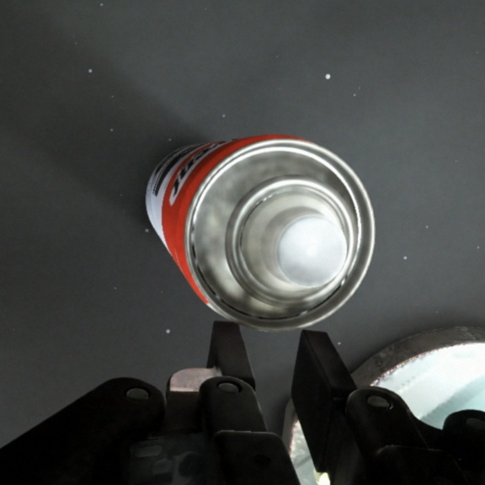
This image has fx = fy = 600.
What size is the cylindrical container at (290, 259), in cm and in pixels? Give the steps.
True size ~ 5.7 cm
Edges: (166, 248), (374, 219)
Apparent size = sqrt((374 - 166)**2 + (248 - 219)**2) = 210 px
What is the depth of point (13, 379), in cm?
32.4
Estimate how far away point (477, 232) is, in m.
0.301
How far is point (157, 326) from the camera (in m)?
0.315
